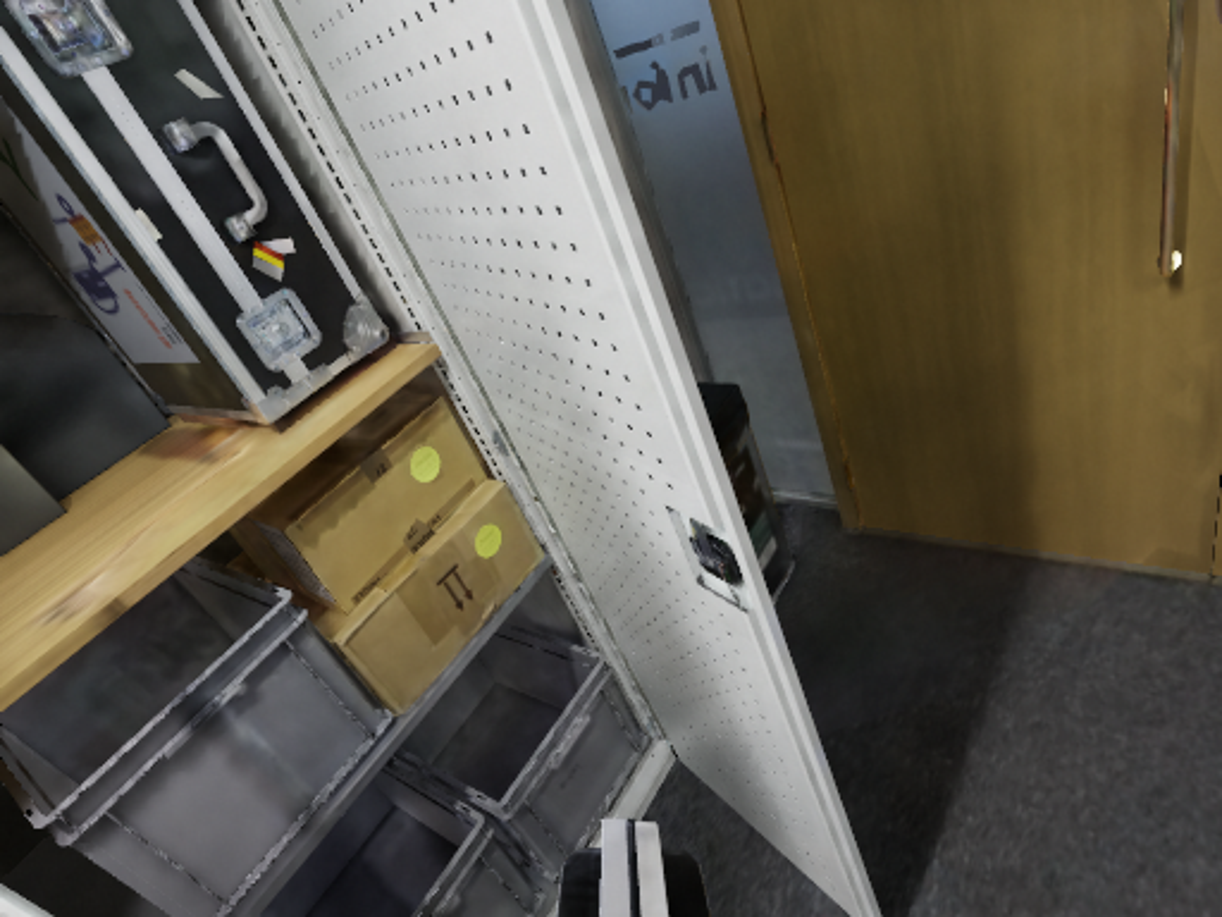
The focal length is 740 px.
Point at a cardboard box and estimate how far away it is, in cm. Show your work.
Location: (423, 643)
Opposite edges: (341, 658), (517, 502)
Span in pixels = sqrt((517 - 341)^2 + (658 - 502)^2) = 235 px
Real span: about 42.1 cm
Distance = focal length * real span / span in pixels = 740 * 42.1 / 235 = 132.6 cm
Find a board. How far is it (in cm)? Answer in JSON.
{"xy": [301, 411], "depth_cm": 119.0}
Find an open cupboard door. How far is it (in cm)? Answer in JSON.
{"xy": [652, 562], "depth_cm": 108.7}
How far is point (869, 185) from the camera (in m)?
1.603
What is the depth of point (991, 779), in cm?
155.6
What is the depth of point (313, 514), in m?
1.168
